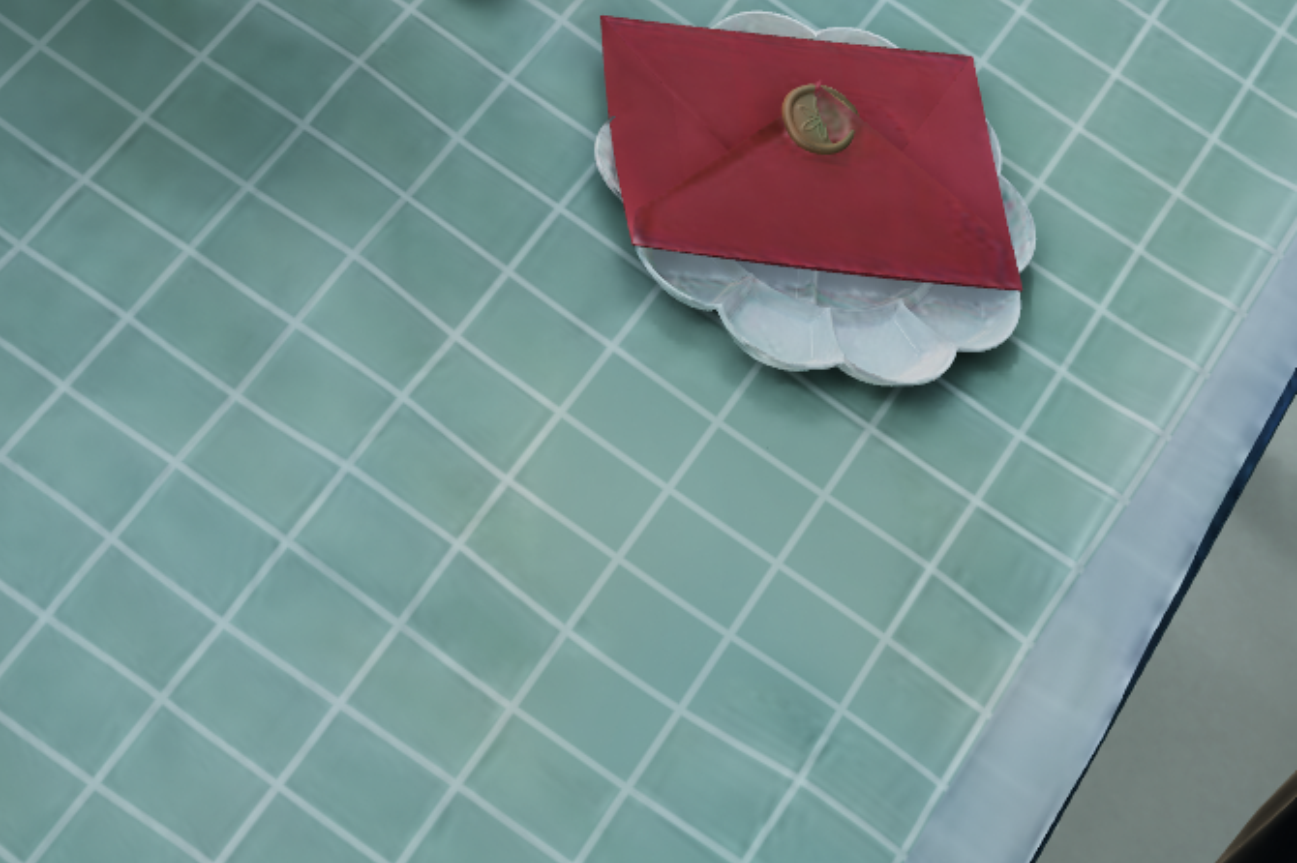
1. Find the depth of the red envelope. Round it.
Looks like 5 feet.
